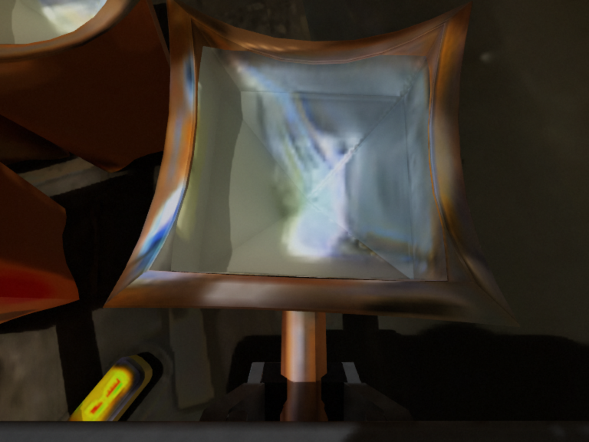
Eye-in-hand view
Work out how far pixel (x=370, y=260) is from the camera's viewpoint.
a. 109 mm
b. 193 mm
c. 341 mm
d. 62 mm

a.

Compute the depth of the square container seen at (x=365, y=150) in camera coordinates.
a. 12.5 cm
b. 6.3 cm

a.

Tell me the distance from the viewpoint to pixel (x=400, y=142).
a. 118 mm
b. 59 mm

a.

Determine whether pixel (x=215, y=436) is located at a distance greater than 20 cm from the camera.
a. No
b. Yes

a.

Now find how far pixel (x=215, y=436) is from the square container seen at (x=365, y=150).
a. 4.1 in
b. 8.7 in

a.

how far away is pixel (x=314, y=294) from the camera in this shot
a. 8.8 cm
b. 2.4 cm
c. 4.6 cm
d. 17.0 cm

a.

